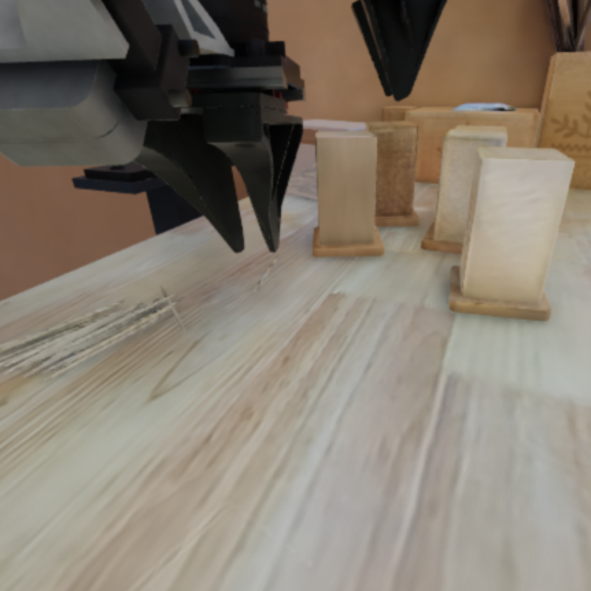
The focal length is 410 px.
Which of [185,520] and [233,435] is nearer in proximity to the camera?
[185,520]

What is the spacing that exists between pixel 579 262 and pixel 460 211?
9.5 centimetres

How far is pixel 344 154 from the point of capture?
28.6cm

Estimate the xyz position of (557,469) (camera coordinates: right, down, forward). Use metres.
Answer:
(0.091, 0.060, 0.130)

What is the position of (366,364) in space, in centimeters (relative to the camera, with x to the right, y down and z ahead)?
(3.5, 3.3, 19.2)

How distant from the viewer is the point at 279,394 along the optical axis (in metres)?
0.178

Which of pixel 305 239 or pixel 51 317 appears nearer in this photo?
pixel 51 317

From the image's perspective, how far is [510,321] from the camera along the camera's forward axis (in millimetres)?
216

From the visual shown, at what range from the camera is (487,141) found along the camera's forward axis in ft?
0.890

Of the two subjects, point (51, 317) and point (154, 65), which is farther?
point (51, 317)

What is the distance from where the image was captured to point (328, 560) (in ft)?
0.371

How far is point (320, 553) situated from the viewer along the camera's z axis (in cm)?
11.5

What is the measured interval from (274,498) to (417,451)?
5.2 cm

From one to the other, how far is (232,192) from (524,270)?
177mm

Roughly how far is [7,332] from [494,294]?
0.269m

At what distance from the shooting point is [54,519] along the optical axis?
0.445ft

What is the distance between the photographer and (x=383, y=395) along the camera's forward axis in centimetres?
17.1

